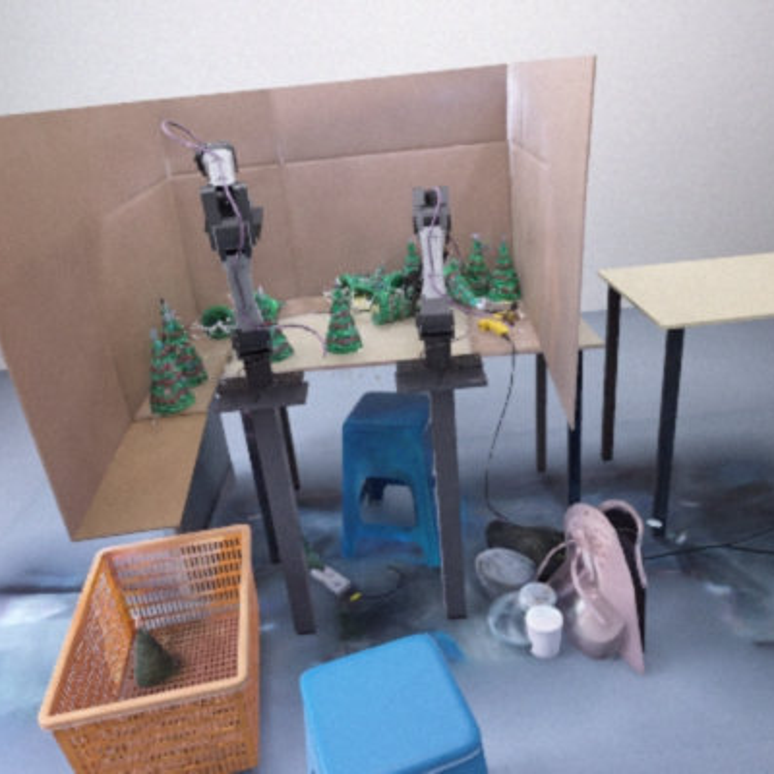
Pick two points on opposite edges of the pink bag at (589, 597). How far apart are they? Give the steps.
Actual size ≈ 37.0 cm
Edges: (587, 655), (593, 507)
Size in the image = sqrt((593 - 587)^2 + (655 - 507)^2) = 148 px
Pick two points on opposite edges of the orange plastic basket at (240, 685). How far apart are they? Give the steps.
Actual size ≈ 44.6 cm
Edges: (62, 649), (259, 649)
Size in the image = 259 - 62 = 197 px
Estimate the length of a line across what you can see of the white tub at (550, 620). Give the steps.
Actual size ≈ 12.5 cm
Edges: (544, 606), (544, 657)
Size in the image = 657 - 606 = 51 px
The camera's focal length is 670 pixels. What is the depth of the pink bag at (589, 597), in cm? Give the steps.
Depth = focal length * actual size / size in the image = 670 * 37.0 / 148 = 167.5 cm
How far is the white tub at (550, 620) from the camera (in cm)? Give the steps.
Depth = focal length * actual size / size in the image = 670 * 12.5 / 51 = 164.2 cm
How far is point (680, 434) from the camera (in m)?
2.632
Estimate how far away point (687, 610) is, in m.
1.808
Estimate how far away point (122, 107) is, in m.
1.699
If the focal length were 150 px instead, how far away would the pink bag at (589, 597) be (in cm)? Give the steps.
Depth = focal length * actual size / size in the image = 150 * 37.0 / 148 = 37.5 cm
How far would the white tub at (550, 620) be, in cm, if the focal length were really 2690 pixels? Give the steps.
Depth = focal length * actual size / size in the image = 2690 * 12.5 / 51 = 659.3 cm
